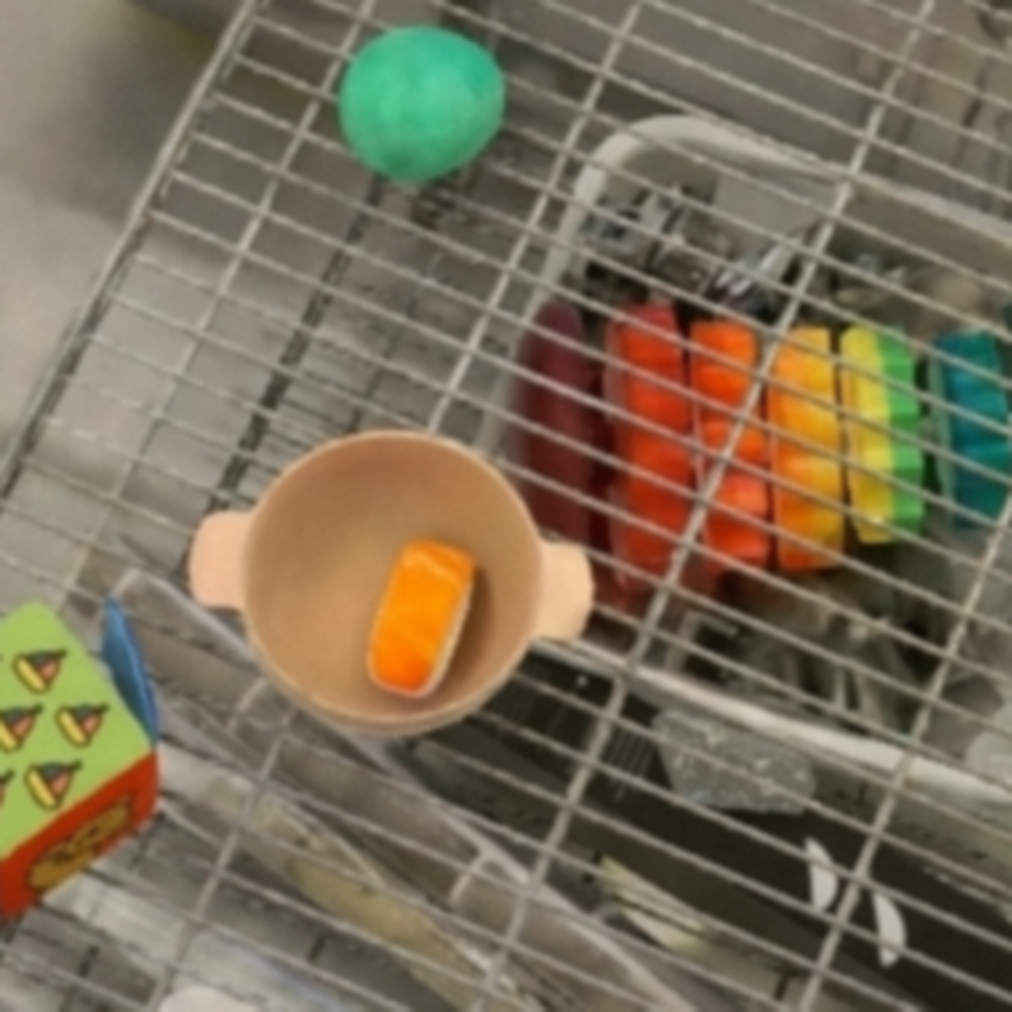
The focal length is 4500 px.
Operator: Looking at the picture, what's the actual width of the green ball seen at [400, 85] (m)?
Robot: 0.07 meters
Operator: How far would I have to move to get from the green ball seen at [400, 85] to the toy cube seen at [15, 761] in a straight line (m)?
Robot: 0.33 meters
